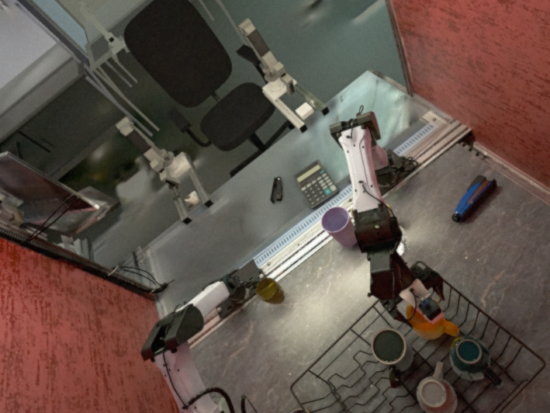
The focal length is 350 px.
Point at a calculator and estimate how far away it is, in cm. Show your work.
Position in the image: (313, 191)
Edge pixels: (302, 193), (328, 175)
Span in the image = sqrt((328 - 302)^2 + (193 - 175)^2) = 32 px
Physical span ≈ 11.4 cm
Distance = focal length * physical span / span in the image = 350 * 11.4 / 32 = 124.7 cm
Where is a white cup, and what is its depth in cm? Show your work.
Position in the image: (436, 405)
Edge pixels: (417, 399), (451, 386)
Span in the image = sqrt((451 - 417)^2 + (399 - 386)^2) = 36 px
Physical span ≈ 7.7 cm
Distance = focal length * physical span / span in the image = 350 * 7.7 / 36 = 74.9 cm
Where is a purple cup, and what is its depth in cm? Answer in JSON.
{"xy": [339, 225], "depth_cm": 110.2}
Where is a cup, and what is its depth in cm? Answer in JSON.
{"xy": [396, 360], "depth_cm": 77.1}
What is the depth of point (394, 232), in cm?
68.7
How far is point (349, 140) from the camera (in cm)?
72.6
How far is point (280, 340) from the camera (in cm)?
104.6
